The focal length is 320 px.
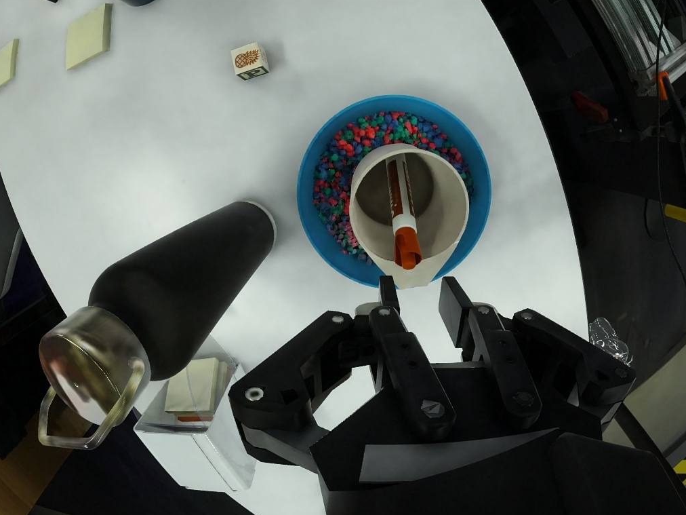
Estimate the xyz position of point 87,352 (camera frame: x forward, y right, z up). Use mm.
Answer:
(93, -99, -37)

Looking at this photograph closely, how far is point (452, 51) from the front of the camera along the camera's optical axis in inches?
11.24

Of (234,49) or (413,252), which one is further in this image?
(234,49)

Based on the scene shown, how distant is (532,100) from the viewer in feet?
0.976

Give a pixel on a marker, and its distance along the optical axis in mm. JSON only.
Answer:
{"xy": [400, 189], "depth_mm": 238}

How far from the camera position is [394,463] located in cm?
6.1

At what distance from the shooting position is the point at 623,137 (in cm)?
37.3

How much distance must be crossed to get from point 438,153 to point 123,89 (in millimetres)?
382

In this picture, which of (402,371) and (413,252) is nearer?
(402,371)

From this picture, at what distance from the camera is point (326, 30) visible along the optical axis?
11.14 inches

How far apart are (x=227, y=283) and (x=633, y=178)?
905 millimetres

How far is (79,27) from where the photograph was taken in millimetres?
253

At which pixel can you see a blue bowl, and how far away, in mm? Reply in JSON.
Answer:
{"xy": [329, 247], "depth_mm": 303}

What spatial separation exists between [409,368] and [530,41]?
4.490 ft

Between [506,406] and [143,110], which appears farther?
[143,110]

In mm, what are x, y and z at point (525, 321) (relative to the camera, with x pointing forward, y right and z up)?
(113, 73, -26)

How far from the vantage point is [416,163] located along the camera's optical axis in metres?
0.284

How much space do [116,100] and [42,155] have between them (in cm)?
17.9

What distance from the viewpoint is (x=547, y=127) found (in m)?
0.846

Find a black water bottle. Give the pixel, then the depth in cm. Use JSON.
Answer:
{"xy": [171, 298], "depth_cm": 14.3}
